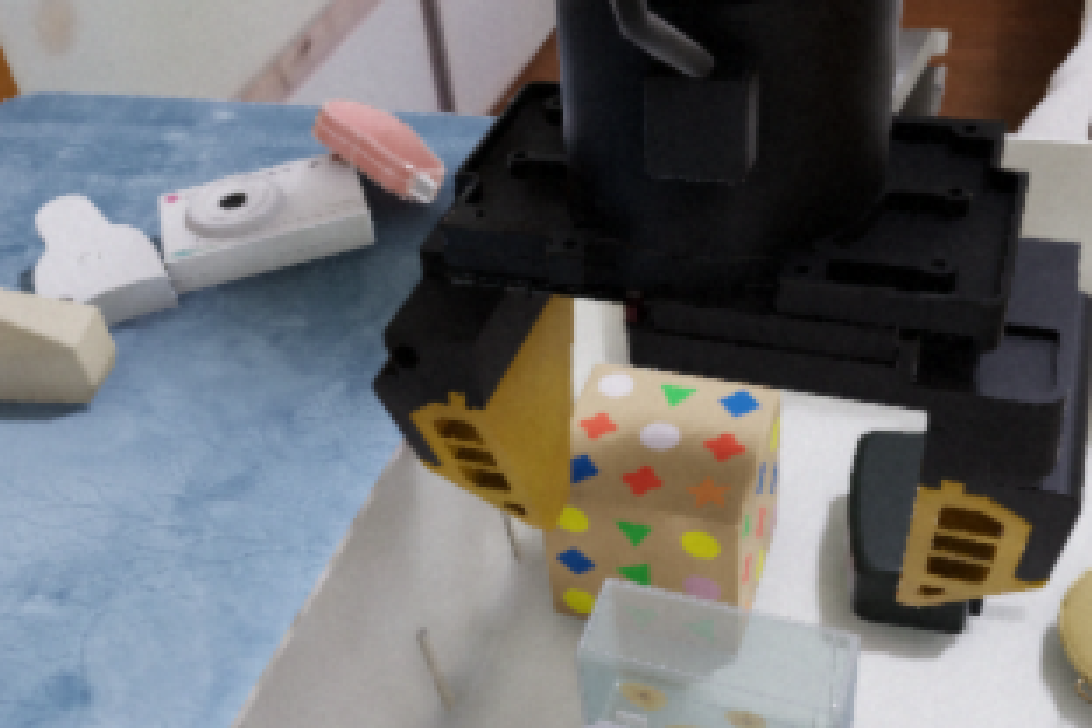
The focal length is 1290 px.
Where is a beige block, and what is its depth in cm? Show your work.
Pixel: (64, 365)
Edges: (24, 401), (43, 297)
Size in the image = √((43 - 24)² + (401 - 297)²) = 106 px
Physical size ≈ 4.5 cm
Distance = focal length × physical size / size in the image = 1290 × 4.5 / 106 = 54.8 cm
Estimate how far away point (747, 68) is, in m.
0.193
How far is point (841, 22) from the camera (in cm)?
19.6
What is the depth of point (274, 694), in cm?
28.9
